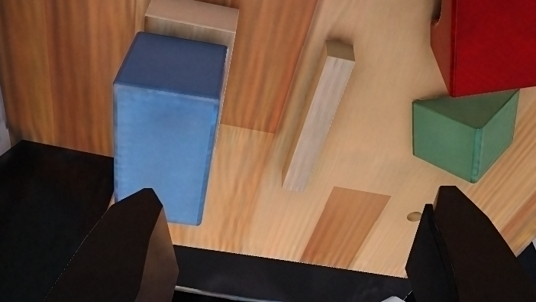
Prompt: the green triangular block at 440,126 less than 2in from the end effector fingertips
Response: no

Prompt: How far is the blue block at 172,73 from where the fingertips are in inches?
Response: 2.3

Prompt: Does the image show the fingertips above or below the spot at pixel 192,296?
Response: above

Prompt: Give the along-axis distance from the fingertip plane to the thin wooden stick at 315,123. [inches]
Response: 2.9

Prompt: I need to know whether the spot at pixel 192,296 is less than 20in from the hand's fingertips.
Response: yes

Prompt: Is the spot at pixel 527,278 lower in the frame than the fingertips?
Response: yes

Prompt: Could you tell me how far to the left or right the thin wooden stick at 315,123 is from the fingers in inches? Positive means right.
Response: 0.4

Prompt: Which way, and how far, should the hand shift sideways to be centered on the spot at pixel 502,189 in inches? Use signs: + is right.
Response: 3.9

